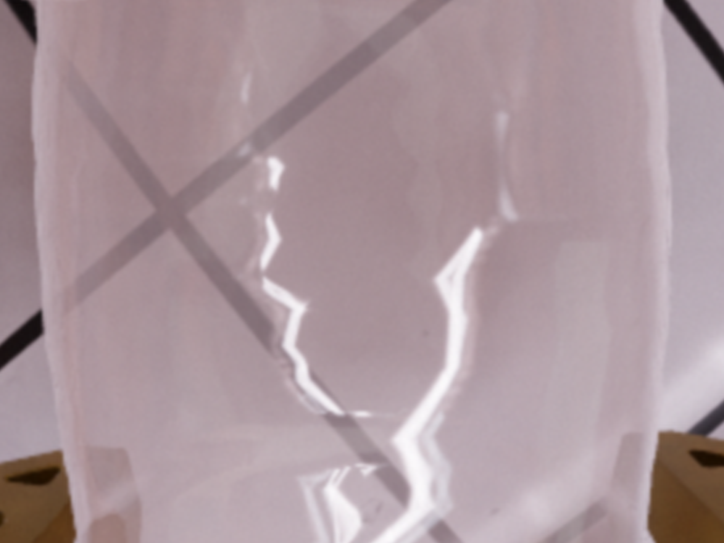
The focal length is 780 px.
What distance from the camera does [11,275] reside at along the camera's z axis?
148mm

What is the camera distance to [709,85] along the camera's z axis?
5.31 inches

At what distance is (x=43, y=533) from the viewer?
0.214 feet

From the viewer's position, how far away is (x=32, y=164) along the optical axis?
0.144m

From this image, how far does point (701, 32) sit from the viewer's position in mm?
133

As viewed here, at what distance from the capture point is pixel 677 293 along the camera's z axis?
14.2 centimetres

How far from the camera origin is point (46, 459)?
0.081m

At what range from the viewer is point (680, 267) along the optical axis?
14.1cm
